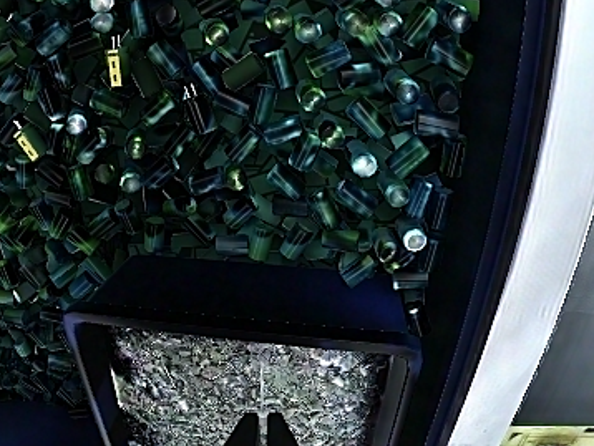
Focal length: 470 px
Distance between point (485,428) and point (382,284) please
Measure in m. Reply in plain English. Answer: That's roughly 0.068 m.
Distance between point (267,334) and point (453,277) please
Measure in m. Reply in plain English. Answer: That's roughly 0.065 m.
Distance between point (546,231) and point (302,77) please
Measure in m. Reply in plain English. Answer: That's roughly 0.094 m.
Depth check: is point (462,196) in front of point (382,284) from the camera's point of view? Write 1 for yes and 0 for no. Answer: 1
